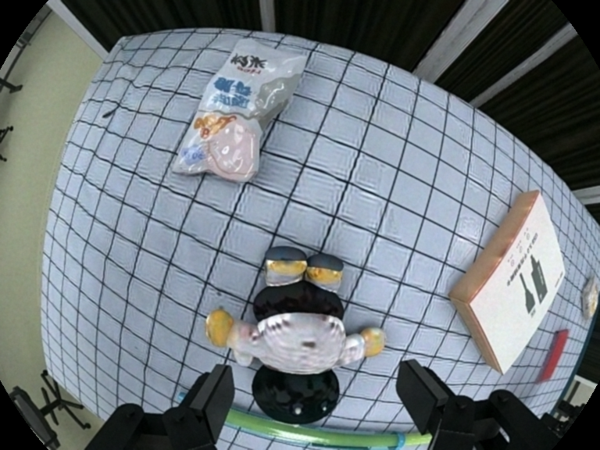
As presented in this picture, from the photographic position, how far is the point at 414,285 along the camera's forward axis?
231 millimetres

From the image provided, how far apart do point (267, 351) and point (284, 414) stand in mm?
63

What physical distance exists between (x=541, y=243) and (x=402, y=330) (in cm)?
24.0

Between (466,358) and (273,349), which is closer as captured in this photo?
(273,349)

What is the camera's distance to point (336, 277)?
0.623 feet

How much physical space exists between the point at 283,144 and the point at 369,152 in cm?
9.2

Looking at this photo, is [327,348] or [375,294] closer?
[327,348]

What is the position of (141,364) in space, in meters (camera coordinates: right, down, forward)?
(-0.210, 0.185, 0.219)

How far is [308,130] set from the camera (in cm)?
23.5

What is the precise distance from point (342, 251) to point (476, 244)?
0.593 ft

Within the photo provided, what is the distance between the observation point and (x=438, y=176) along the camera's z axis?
23.6 cm

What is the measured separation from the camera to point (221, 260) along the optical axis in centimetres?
22.8

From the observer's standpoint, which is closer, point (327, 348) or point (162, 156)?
point (327, 348)

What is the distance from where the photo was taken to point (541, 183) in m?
0.242

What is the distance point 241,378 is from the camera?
223 mm

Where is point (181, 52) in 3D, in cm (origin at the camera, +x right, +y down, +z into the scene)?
(-16.8, -24.4, 23.6)

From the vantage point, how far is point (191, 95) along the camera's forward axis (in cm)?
23.4
